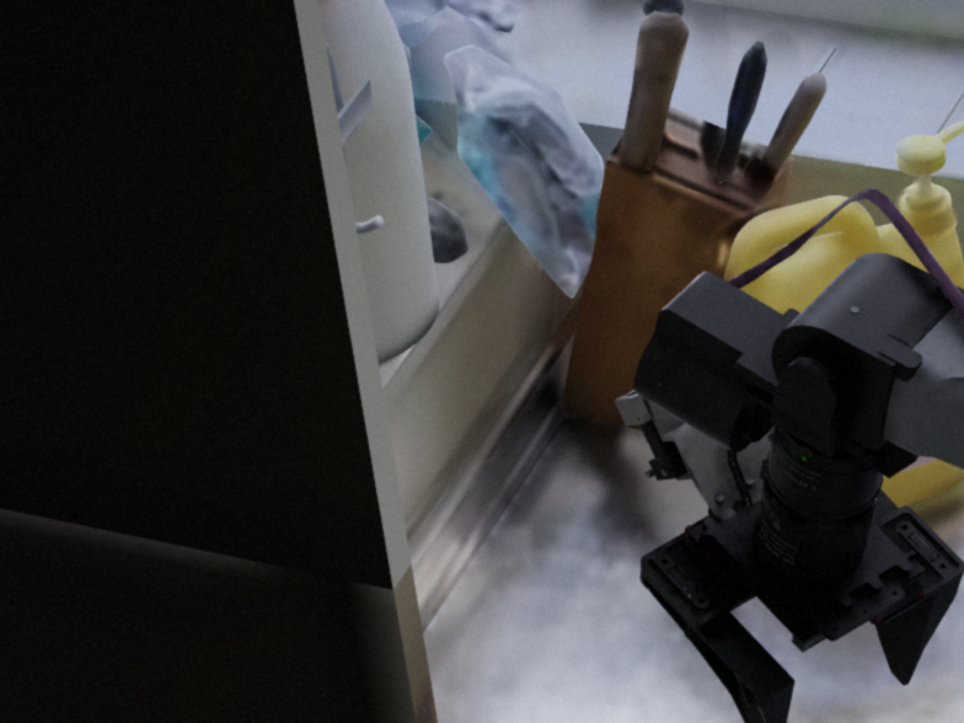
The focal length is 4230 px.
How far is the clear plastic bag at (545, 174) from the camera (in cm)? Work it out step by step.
Real span ~ 15.8 cm
Edges: (454, 50), (595, 243)
Apparent span = sqrt((595 - 454)**2 + (243 - 50)**2) = 239 px
Distance from the camera = focal length * real span / apparent span = 4230 * 15.8 / 239 = 279.6 cm
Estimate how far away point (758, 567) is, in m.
2.12
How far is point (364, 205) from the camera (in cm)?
252.9
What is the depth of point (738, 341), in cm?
204.7
